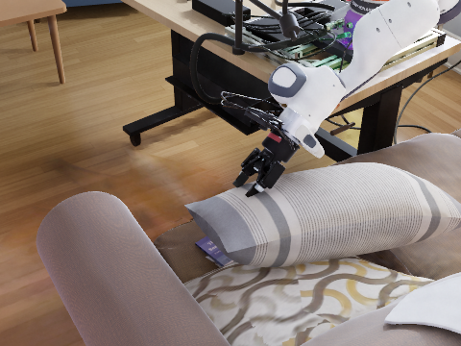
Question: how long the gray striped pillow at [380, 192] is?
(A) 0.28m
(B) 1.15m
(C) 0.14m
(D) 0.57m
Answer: D

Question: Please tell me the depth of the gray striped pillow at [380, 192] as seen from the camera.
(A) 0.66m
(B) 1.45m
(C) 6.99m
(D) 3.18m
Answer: B

